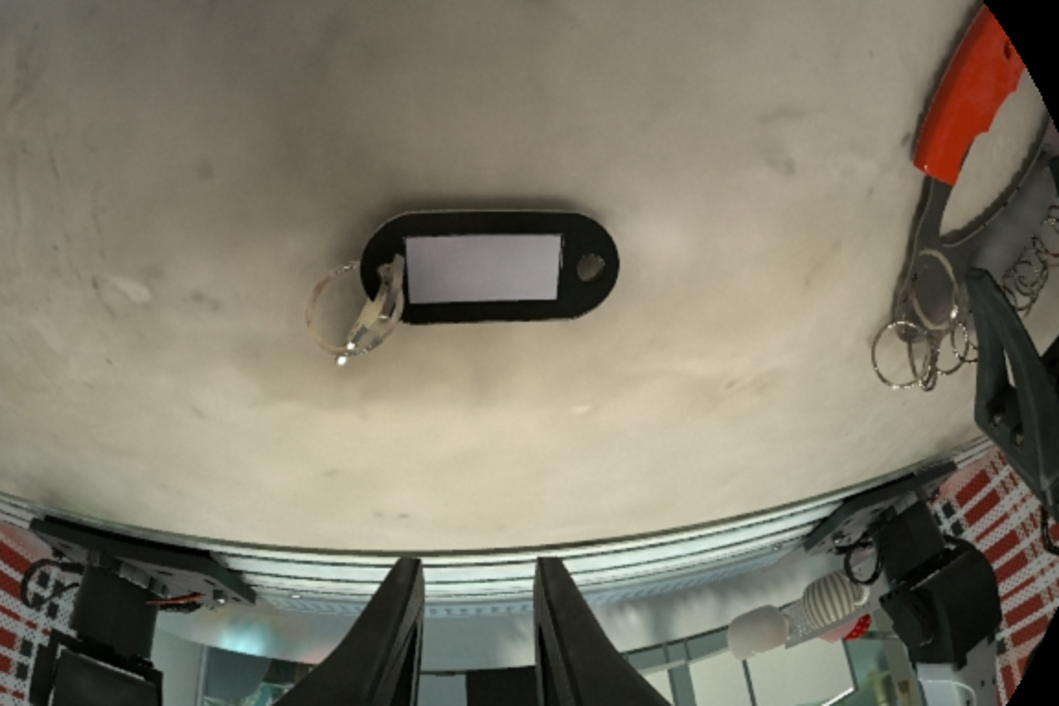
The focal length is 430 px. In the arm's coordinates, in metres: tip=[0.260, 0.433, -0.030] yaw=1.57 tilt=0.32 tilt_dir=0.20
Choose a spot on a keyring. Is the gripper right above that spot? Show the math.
Keyring: at (949, 306)
Going straight down, the gripper lands at: (470, 433)
Error right in the image: about 0.180 m
Error up in the image: about 0.052 m
Image right, in the arm's axes = (cos(yaw), sin(yaw)) = (cos(1.57), sin(1.57)) = (0.001, 1.000)
Image up, in the arm's axes = (-sin(yaw), cos(yaw)) = (-1.000, 0.001)
Move = error right * image right + error up * image up = 0.180 * (0.001, 1.000) + 0.052 * (-1.000, 0.001) = (-0.052, 0.180) m
New position = tip + move = (0.260, 0.433) + (-0.052, 0.180) = (0.208, 0.613) m
Length of the move = sqrt((-0.052)^2 + 0.180^2) = 0.187 m
Lined up (within 0.02 m)? 0.187 >= 0.02, so no
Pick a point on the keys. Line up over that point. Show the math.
Keys: at (445, 284)
Going straight down, the gripper lands at: (470, 433)
Error right in the image: about -0.003 m
Error up in the image: about 0.056 m
Image right, in the arm's axes = (cos(yaw), sin(yaw)) = (cos(1.57), sin(1.57)) = (0.001, 1.000)
Image up, in the arm's axes = (-sin(yaw), cos(yaw)) = (-1.000, 0.001)
Move = error right * image right + error up * image up = -0.003 * (0.001, 1.000) + 0.056 * (-1.000, 0.001) = (-0.056, -0.003) m
New position = tip + move = (0.260, 0.433) + (-0.056, -0.003) = (0.204, 0.430) m
Length of the move = sqrt((-0.056)^2 + (-0.003)^2) = 0.056 m
Lined up before the move (within 0.02 m)? 0.056 >= 0.02, so no
